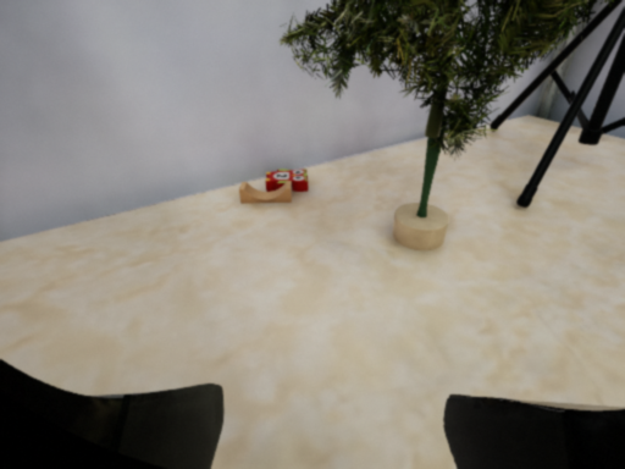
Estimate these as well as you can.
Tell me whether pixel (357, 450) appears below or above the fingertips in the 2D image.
Below.
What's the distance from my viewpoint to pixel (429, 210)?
~422 millimetres.
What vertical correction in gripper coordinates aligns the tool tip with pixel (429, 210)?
Down: 32 millimetres.
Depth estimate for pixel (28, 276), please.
~382 millimetres.
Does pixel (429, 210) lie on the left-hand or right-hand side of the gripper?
Right.
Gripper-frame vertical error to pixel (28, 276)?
Down: 88 millimetres.
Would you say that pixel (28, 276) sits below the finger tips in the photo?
No.
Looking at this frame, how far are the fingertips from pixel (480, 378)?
~211 millimetres.
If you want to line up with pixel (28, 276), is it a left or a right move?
Left.
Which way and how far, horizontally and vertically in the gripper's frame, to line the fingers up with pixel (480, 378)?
Right: 123 millimetres, then down: 112 millimetres.
